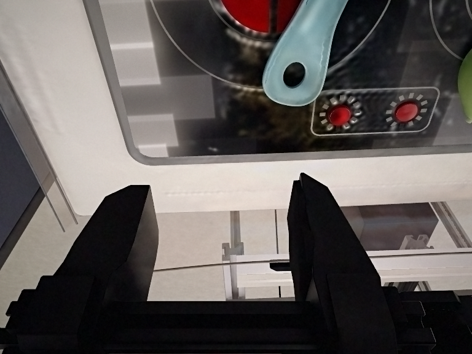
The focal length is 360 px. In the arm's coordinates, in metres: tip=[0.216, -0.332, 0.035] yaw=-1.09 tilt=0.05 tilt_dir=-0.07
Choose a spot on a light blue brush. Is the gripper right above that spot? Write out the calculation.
Light blue brush: pixel (315, 39)
Spot straight below the gripper: (222, 73)
Offset right in the picture ≈ 0.043 m
Offset up in the picture ≈ 0.019 m
Picture right, in the arm's axes = (cos(yaw), sin(yaw)) = (cos(-1.09), sin(-1.09)) = (0.462, -0.887)
Picture up, in the arm's axes = (-sin(yaw), cos(yaw)) = (0.887, 0.462)
Move = offset right · picture right + offset up · picture up = 0.043 · (0.462, -0.887) + 0.019 · (0.887, 0.462) = (0.037, -0.029) m
Target = tip + move = (0.216, -0.332) + (0.037, -0.029) = (0.253, -0.361) m
Distance to move = √(0.037² + (-0.029)²) = 0.047 m
Lined up (within 0.02 m)? 0.047 ≥ 0.02, so no
